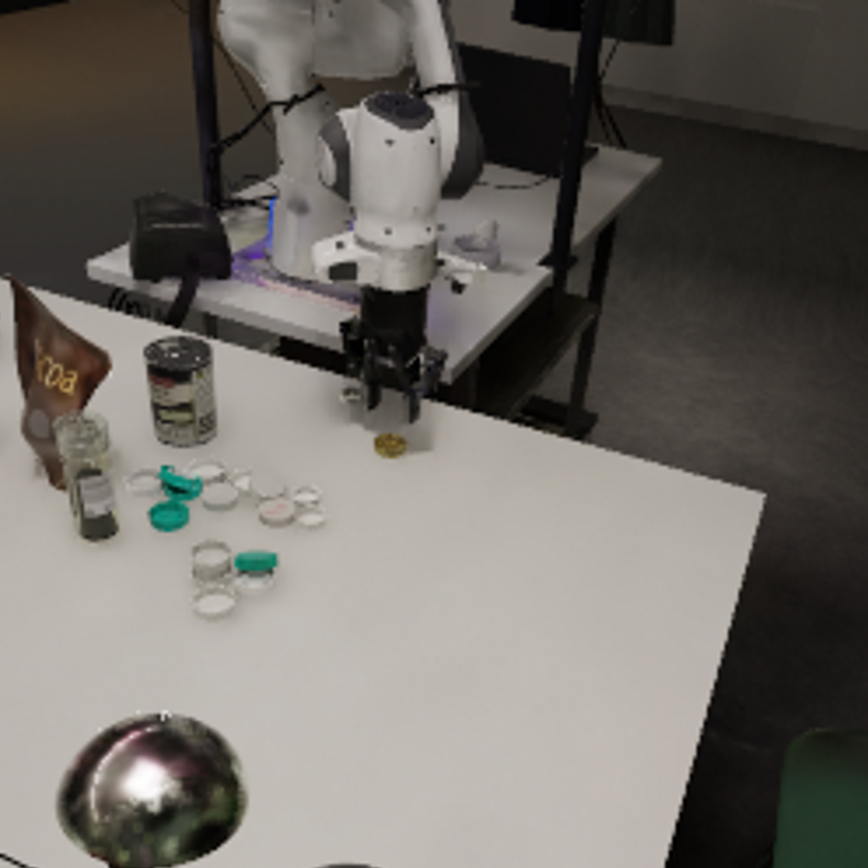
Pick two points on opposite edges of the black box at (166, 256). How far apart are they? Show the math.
True size ≈ 15.1 cm
Edge pixels: (133, 277), (220, 223)
Size in the image = √((220 - 133)² + (277 - 223)²) = 102 px
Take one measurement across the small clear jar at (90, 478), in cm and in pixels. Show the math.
True size ≈ 13.5 cm
Edge pixels: (77, 409), (103, 541)
Size in the image = √((103 - 77)² + (541 - 409)²) = 135 px
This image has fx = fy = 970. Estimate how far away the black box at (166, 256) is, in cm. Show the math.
Distance = focal length × true size / size in the image = 970 × 15.1 / 102 = 143.6 cm
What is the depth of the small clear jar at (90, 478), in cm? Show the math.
Distance = focal length × true size / size in the image = 970 × 13.5 / 135 = 97.0 cm
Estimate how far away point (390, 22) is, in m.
1.275
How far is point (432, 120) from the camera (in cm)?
94.3
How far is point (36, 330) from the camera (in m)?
1.002
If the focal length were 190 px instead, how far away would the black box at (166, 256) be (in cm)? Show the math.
Distance = focal length × true size / size in the image = 190 × 15.1 / 102 = 28.1 cm
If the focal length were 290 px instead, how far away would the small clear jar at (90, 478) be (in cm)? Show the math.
Distance = focal length × true size / size in the image = 290 × 13.5 / 135 = 29.0 cm
